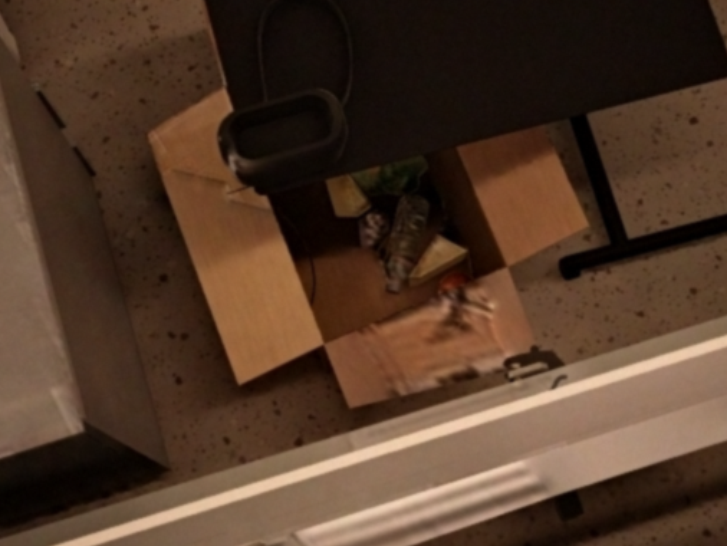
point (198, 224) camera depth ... 2.09 metres.
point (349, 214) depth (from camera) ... 2.33 metres.
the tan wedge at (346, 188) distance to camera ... 2.34 metres.
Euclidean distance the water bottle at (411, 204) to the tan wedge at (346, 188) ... 0.14 metres.
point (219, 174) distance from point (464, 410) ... 0.61 metres.
